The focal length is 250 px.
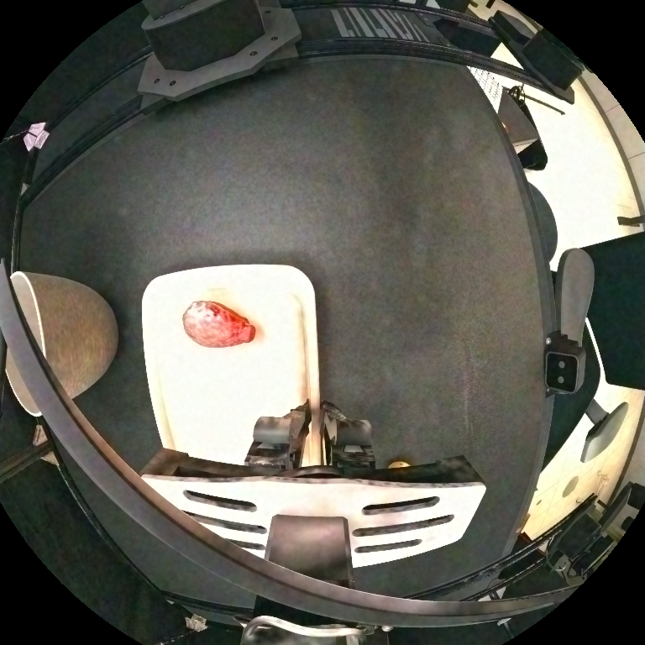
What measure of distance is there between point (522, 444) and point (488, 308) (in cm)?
18.9

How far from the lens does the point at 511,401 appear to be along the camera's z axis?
0.216 metres

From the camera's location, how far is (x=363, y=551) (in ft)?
0.261

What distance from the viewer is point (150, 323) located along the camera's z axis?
185 millimetres

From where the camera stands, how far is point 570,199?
0.914 metres

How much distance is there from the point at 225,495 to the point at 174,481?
0.022 metres

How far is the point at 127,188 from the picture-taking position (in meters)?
0.196

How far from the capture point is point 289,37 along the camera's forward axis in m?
0.147

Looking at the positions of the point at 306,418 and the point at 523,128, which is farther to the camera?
the point at 523,128

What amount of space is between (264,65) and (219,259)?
218 millimetres

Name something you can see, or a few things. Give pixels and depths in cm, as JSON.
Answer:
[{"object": "reddish oval toy", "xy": [212, 331], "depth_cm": 15.8}]

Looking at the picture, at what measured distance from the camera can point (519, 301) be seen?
207 mm

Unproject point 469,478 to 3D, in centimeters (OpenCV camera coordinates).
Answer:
(6.3, 6.7, 8.2)

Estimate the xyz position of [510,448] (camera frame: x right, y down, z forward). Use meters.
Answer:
(0.227, 0.153, 0.222)

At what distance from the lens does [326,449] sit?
149 millimetres

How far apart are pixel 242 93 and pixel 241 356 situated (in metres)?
0.278

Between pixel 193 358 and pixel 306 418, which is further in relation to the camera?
pixel 193 358

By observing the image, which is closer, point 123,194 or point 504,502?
point 123,194
